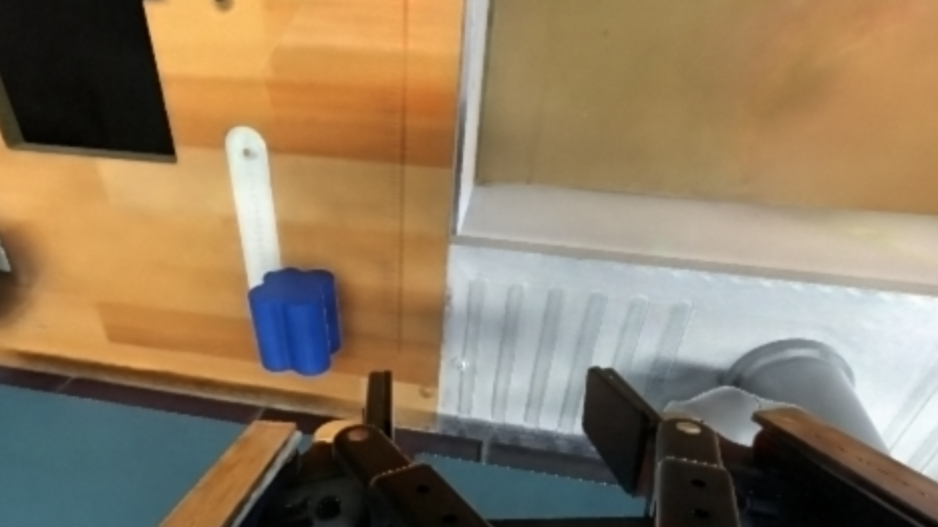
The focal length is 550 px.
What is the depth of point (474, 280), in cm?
26.0
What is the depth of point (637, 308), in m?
0.251
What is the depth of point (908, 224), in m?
0.289
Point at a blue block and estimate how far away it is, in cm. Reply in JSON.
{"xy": [300, 318], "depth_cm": 24.6}
